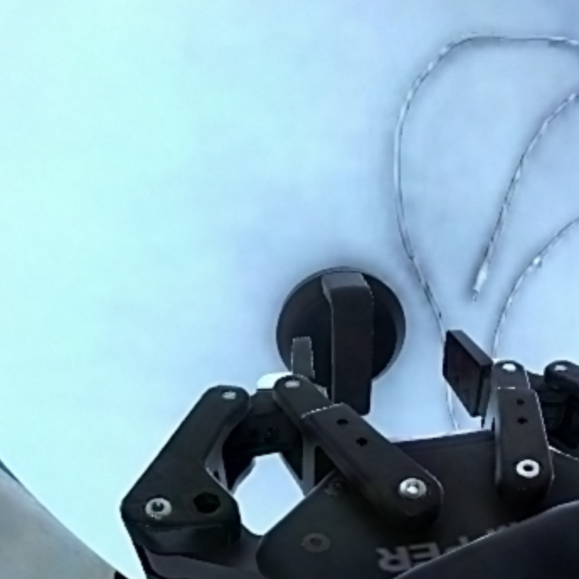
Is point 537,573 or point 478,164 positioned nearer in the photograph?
point 537,573

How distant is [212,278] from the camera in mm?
235

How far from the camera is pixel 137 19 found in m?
0.19

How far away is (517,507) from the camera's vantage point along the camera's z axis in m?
0.06

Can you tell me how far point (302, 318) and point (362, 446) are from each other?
0.442 feet

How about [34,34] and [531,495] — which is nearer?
[531,495]

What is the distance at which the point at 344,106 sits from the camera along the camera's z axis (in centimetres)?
21.1

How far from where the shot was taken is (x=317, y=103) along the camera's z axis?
21.0 centimetres

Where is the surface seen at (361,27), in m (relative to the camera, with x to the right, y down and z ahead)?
(0.042, -0.152, 0.198)

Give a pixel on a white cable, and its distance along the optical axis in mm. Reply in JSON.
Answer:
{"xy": [401, 221], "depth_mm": 201}

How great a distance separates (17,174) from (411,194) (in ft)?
0.83

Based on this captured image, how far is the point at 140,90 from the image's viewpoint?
0.677 ft

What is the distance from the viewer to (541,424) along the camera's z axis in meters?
0.08

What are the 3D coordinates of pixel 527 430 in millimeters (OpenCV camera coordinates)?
(55, 35, 80)

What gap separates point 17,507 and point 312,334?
2.605 ft

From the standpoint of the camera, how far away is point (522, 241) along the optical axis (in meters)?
0.23

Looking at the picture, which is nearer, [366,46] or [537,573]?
[537,573]

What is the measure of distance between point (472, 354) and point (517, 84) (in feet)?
0.61
